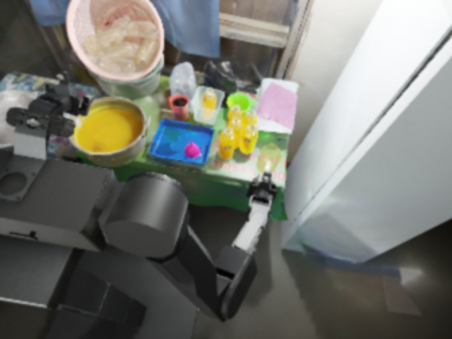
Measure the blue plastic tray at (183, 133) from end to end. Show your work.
Actual size ~ 24.0 cm
Endpoints: (154, 136), (210, 147)
Size in the image = sqrt((210 - 154)**2 + (147 - 136)**2) = 57 px
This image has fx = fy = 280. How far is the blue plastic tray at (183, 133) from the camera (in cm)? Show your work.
Distance from the camera = focal length * actual size / size in the image = 280 * 24.0 / 57 = 117.9 cm
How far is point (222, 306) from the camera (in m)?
0.690
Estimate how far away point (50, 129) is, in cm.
46.1
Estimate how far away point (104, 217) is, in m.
0.456
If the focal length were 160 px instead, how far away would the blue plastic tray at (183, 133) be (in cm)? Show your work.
Distance from the camera = focal length * actual size / size in the image = 160 * 24.0 / 57 = 67.4 cm
